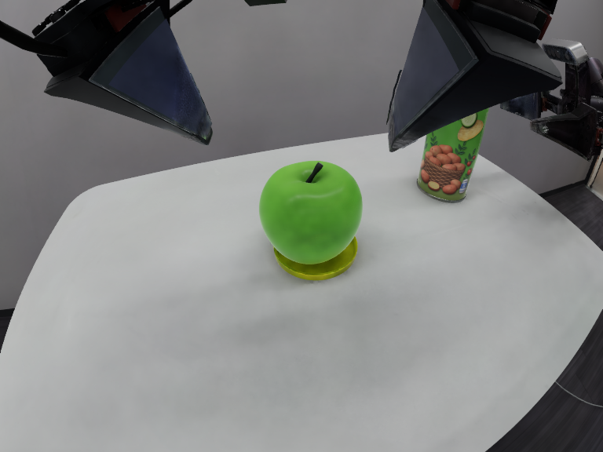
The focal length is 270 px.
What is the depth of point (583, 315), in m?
0.139
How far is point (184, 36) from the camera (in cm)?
49.3
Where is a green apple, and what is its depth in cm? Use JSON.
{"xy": [312, 222], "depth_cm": 16.9}
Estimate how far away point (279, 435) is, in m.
0.115
